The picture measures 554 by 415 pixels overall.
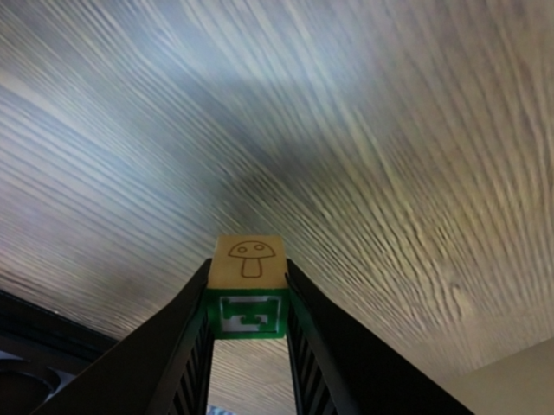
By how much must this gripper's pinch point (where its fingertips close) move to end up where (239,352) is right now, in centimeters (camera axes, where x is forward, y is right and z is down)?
(20.4, -4.1, 17.6)

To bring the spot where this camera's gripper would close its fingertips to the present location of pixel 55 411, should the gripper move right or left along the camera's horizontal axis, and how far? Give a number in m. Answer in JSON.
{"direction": "left", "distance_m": 0.019}

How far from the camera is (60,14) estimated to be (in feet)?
0.40

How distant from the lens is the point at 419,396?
1.42 inches

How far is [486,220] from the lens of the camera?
0.24 metres

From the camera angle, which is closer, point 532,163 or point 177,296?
point 177,296

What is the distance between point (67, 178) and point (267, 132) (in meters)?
0.17

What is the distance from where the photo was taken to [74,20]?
123 mm

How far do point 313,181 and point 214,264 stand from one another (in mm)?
134

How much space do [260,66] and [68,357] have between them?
37.6cm

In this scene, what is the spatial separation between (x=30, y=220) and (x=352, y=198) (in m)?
0.29

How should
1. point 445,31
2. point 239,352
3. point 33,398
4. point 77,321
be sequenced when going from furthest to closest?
point 239,352, point 77,321, point 33,398, point 445,31

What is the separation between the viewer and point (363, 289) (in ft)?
0.89

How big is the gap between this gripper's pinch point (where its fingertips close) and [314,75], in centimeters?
14.1

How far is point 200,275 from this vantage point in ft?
0.25

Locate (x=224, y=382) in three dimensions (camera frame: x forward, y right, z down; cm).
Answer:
(33.6, -8.4, 27.6)

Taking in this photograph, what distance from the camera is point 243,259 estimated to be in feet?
0.27

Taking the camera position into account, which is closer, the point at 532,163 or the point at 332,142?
the point at 332,142

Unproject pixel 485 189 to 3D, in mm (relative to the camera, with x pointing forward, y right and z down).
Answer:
(221, 201, -17)

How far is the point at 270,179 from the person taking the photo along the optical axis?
187mm

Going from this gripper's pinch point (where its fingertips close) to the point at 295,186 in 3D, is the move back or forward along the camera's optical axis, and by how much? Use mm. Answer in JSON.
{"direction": "forward", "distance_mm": 95}

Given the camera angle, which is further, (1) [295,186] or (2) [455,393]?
(2) [455,393]

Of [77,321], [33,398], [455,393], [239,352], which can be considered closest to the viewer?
[33,398]

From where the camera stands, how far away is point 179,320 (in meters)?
0.05

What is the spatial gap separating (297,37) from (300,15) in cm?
1.2

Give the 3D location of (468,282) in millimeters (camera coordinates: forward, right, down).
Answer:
(287, 241, 95)

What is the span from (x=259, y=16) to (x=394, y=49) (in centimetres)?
9.5
